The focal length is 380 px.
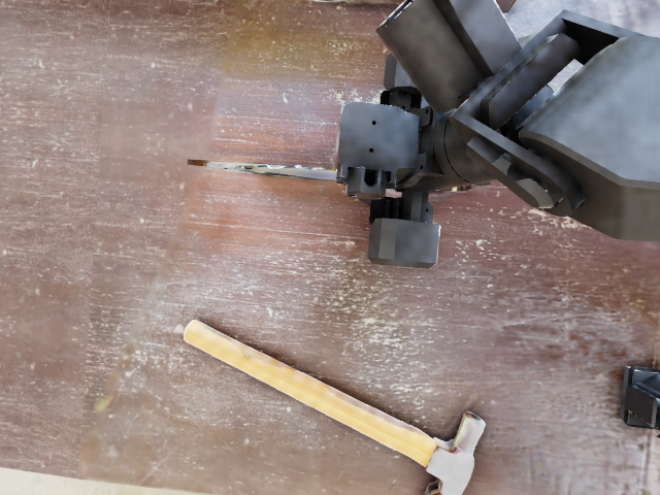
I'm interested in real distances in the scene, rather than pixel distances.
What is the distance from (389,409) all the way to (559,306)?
22.7cm

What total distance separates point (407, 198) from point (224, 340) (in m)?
0.27

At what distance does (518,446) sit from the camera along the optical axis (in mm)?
434

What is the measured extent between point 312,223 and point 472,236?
185 mm

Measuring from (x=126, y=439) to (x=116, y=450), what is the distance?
0.064 ft

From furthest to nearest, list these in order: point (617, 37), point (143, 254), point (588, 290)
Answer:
point (143, 254)
point (588, 290)
point (617, 37)

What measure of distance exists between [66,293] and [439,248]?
464 mm

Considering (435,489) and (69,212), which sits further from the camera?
(69,212)

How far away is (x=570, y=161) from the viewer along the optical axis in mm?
154

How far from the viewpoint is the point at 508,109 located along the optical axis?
190 mm

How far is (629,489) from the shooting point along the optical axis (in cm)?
42.5

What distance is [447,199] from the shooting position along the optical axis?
43.4 centimetres

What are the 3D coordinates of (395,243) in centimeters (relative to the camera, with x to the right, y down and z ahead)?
(5.3, -0.3, 30.8)

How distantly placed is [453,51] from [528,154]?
0.229 feet

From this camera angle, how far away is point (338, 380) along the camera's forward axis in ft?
1.48

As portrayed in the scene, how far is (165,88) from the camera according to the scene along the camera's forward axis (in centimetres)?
45.9

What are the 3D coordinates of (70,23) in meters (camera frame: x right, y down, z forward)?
(-0.321, -0.278, 0.468)

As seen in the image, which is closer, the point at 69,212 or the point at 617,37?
the point at 617,37

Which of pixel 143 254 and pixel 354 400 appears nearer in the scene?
pixel 354 400

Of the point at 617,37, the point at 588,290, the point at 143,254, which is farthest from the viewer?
the point at 143,254

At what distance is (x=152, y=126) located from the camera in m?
0.46

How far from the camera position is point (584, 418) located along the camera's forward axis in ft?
1.40

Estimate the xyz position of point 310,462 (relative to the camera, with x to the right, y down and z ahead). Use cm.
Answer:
(-2.3, 25.9, 45.5)
